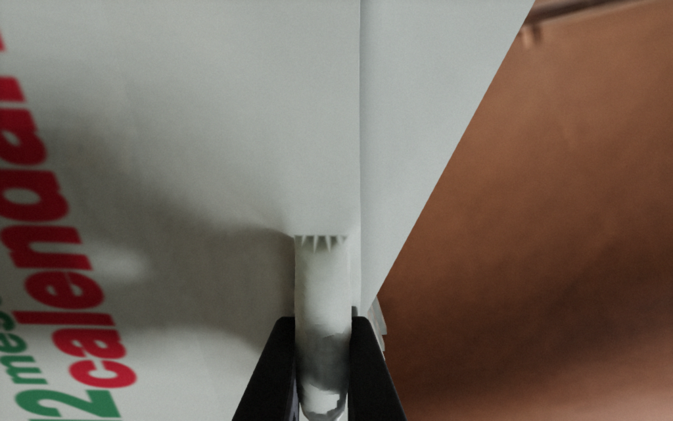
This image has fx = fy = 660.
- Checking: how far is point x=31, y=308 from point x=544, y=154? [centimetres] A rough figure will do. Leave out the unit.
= 14
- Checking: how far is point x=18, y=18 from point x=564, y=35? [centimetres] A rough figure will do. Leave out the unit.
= 12
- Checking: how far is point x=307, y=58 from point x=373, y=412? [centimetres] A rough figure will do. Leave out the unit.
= 5
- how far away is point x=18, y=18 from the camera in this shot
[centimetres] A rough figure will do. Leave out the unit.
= 9
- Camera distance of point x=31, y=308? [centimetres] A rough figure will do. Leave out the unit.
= 14
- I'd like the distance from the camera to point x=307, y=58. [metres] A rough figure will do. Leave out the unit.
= 0.09
